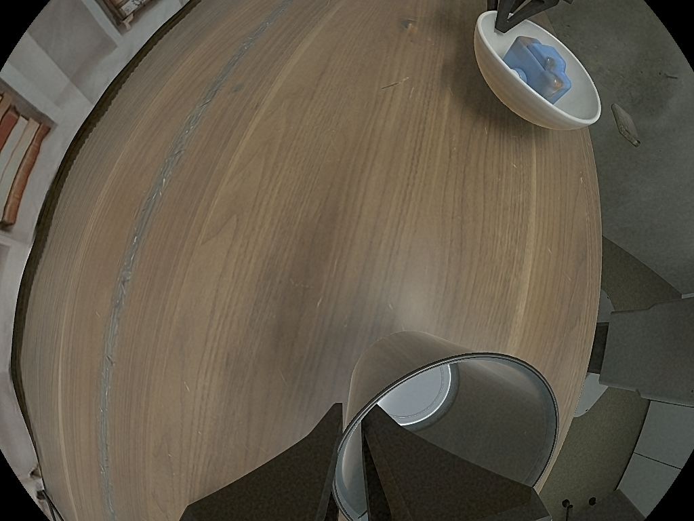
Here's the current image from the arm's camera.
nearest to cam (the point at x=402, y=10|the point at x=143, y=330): point at x=143, y=330
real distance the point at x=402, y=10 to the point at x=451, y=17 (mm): 79
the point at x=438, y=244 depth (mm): 207
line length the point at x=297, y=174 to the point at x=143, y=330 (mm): 198
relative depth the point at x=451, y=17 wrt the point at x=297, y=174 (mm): 58
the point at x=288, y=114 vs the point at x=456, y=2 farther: point at x=456, y=2
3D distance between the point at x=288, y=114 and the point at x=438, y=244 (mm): 184
